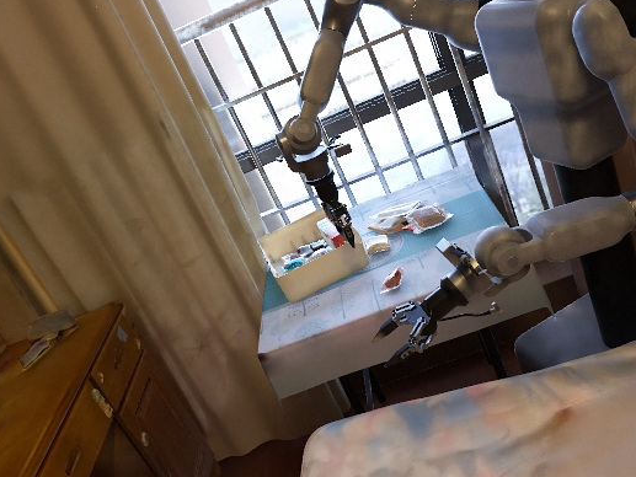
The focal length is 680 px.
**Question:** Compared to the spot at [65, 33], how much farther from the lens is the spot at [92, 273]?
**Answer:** About 0.31 metres further away.

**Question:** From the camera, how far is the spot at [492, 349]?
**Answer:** It's roughly 1.79 metres from the lens.

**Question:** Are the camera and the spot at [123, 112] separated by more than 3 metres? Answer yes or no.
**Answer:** No.

